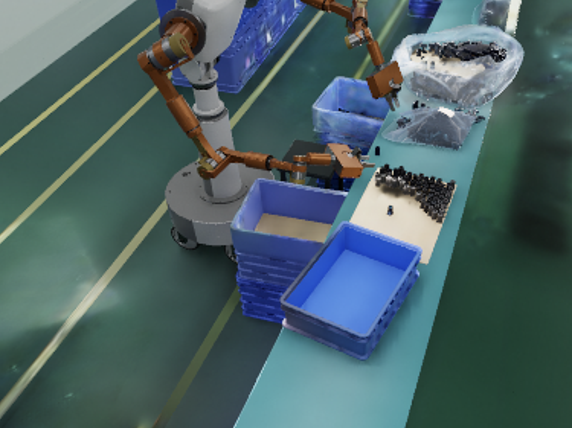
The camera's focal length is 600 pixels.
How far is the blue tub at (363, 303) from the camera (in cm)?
181.2
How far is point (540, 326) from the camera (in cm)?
179.8
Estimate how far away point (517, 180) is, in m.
2.288
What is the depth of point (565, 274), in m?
1.945
